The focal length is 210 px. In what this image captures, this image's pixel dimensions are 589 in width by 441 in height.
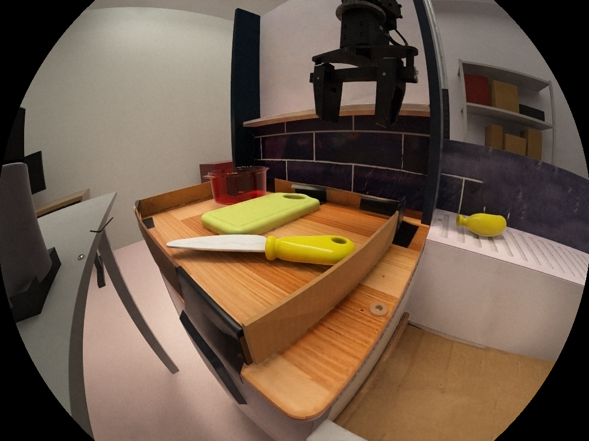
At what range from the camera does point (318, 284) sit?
0.076 metres

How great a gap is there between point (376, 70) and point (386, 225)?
0.119 m

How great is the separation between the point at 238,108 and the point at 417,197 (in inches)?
13.99

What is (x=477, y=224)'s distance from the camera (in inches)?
5.87

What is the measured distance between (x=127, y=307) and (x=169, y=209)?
504 mm

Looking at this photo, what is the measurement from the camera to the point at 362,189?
284 millimetres

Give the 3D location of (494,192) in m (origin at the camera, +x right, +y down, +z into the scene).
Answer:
(0.264, -0.038, 0.177)

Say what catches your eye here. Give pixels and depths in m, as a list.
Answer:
- knife (320, 244): 0.126 m
- green cutting board (277, 213): 0.201 m
- low brown wall (316, 190): 0.280 m

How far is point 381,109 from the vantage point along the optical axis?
0.396 ft

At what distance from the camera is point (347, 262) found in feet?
0.293

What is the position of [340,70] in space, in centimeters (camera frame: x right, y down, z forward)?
(4.0, -12.8, 14.0)

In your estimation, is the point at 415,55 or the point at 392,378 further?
the point at 392,378

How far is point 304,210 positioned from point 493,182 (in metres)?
0.258

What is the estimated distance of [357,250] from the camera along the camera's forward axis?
0.097 meters

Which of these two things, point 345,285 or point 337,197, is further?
point 337,197

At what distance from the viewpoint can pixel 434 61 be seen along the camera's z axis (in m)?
0.126

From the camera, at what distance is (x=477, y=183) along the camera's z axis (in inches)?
7.61

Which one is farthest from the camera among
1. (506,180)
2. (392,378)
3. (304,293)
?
(506,180)
